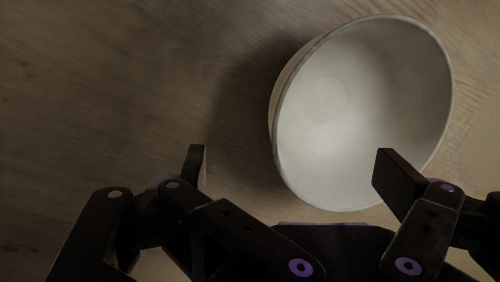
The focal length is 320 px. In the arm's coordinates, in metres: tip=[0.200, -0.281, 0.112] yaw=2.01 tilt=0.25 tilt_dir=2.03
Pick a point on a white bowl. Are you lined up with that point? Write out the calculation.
White bowl: pixel (403, 98)
Going straight down, the gripper lands at: (235, 99)
Offset right in the picture ≈ 0.142 m
Offset up in the picture ≈ 0.004 m
Picture right, in the arm's axes = (cos(yaw), sin(yaw)) = (cos(2.01), sin(2.01)) = (-0.425, 0.905)
Picture up, in the arm's axes = (-sin(yaw), cos(yaw)) = (-0.905, -0.425)
Move = offset right × picture right + offset up × picture up = 0.142 × (-0.425, 0.905) + 0.004 × (-0.905, -0.425) = (-0.064, 0.127) m
Target = tip + move = (0.200, -0.281) + (-0.064, 0.127) = (0.136, -0.154) m
Length of the move = √((-0.064)² + 0.127²) = 0.142 m
Lined up (within 0.02 m)? 0.142 ≥ 0.02, so no
